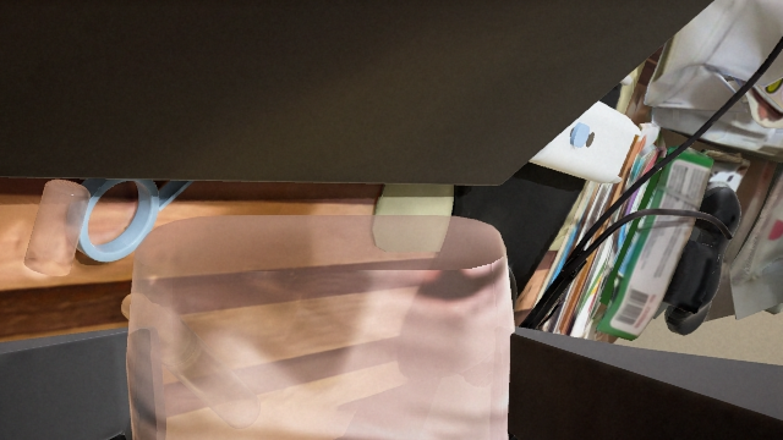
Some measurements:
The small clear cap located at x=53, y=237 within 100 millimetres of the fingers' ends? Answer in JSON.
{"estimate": false}
